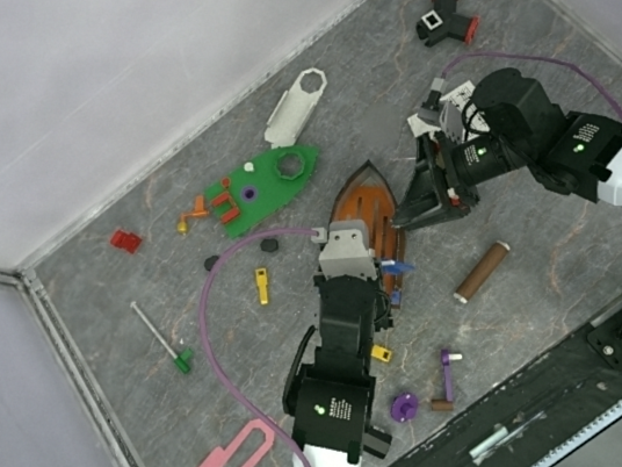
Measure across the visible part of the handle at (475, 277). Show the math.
Real size: about 12.3 cm
Edges: (458, 300), (505, 242)
Size in pixels = sqrt((505 - 458)^2 + (300 - 242)^2) = 75 px
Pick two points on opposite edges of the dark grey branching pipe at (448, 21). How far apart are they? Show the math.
Real size: about 8.8 cm
Edges: (430, 12), (474, 34)
Size in pixels = sqrt((474 - 430)^2 + (34 - 12)^2) = 49 px
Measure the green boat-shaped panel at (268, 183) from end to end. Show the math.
Real size: about 22.4 cm
Edges: (218, 217), (319, 149)
Size in pixels = sqrt((319 - 218)^2 + (217 - 149)^2) = 122 px
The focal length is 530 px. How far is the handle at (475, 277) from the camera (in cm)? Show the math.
Depth = focal length * real size / size in pixels = 530 * 12.3 / 75 = 86.9 cm
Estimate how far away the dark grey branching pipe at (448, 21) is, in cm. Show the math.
Depth = focal length * real size / size in pixels = 530 * 8.8 / 49 = 95.2 cm
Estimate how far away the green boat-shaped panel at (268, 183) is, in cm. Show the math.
Depth = focal length * real size / size in pixels = 530 * 22.4 / 122 = 97.3 cm
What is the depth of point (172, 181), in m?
1.07
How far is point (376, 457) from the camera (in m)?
0.85
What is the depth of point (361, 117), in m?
1.01
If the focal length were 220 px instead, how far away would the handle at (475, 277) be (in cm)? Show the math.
Depth = focal length * real size / size in pixels = 220 * 12.3 / 75 = 36.1 cm
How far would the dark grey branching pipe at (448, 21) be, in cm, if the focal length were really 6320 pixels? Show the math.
Depth = focal length * real size / size in pixels = 6320 * 8.8 / 49 = 1135.0 cm
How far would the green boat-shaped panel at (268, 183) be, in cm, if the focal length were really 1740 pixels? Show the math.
Depth = focal length * real size / size in pixels = 1740 * 22.4 / 122 = 319.5 cm
